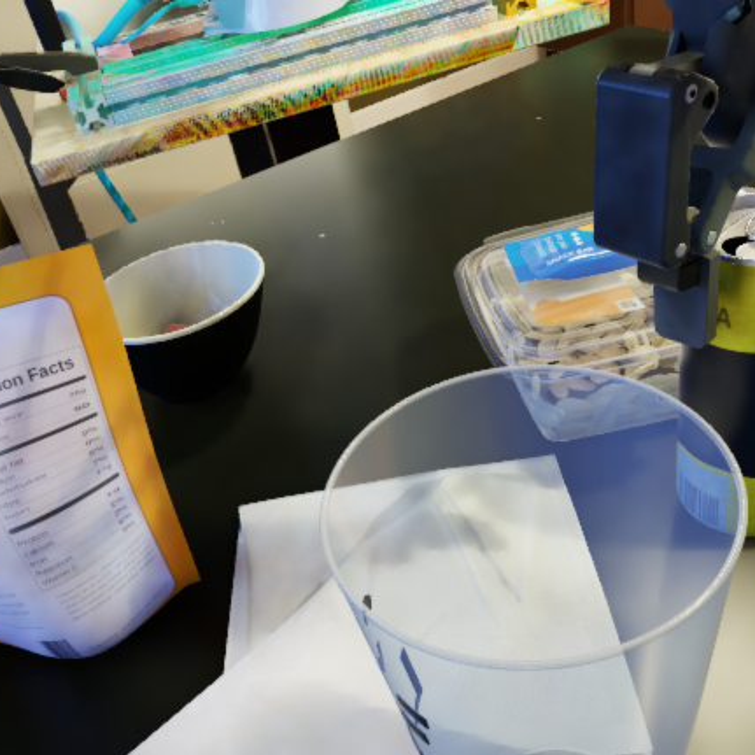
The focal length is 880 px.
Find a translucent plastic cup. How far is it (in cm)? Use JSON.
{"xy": [507, 587], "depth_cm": 27.4}
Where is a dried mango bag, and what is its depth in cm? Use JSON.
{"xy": [35, 384], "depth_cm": 32.9}
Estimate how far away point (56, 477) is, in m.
0.35
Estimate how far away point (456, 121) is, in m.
0.86
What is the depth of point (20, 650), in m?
0.42
